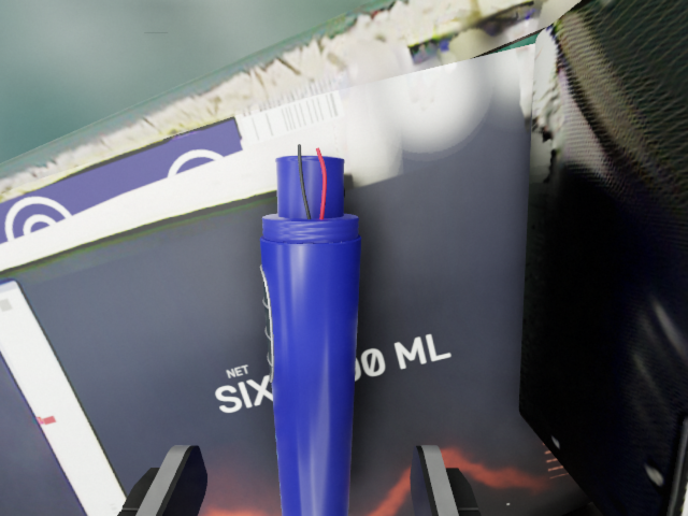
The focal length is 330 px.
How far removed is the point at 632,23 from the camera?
92mm

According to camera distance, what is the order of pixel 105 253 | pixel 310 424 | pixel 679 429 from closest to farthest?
pixel 679 429, pixel 310 424, pixel 105 253

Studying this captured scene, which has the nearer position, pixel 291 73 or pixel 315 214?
pixel 315 214

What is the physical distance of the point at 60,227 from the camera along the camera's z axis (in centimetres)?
14.9

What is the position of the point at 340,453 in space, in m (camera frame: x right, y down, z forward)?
(-0.002, 0.083, 0.138)

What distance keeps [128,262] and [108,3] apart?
0.116m

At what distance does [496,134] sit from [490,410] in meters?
0.136

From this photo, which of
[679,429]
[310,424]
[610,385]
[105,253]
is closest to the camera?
[679,429]

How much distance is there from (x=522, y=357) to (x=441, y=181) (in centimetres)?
9.4

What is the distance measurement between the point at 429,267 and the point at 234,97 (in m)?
0.116

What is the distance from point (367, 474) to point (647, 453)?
0.126 meters

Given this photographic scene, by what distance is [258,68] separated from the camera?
140 mm

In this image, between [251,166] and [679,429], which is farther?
[251,166]

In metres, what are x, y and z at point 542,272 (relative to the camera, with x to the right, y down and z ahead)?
(0.085, 0.006, 0.139)

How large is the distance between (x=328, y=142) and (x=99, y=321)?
0.140 m

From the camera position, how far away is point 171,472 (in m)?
0.090

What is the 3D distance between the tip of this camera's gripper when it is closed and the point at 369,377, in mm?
67

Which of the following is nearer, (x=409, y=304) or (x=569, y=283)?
(x=569, y=283)

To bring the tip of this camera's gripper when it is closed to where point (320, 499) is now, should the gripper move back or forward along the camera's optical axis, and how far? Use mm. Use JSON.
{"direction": "forward", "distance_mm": 35}

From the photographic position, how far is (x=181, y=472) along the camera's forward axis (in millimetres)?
90

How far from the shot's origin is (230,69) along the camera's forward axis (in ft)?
0.458

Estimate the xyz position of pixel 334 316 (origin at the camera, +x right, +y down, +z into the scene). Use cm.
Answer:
(-0.3, 2.2, 12.1)

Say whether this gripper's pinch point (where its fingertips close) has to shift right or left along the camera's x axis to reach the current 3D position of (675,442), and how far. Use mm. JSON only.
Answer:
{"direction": "right", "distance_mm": 100}

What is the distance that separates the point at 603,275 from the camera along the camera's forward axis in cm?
10.7

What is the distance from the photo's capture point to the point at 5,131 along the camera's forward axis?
0.154 metres

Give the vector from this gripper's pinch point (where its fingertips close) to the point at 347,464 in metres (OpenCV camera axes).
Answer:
(0.013, 0.027, 0.042)

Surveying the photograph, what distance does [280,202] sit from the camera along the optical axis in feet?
0.397
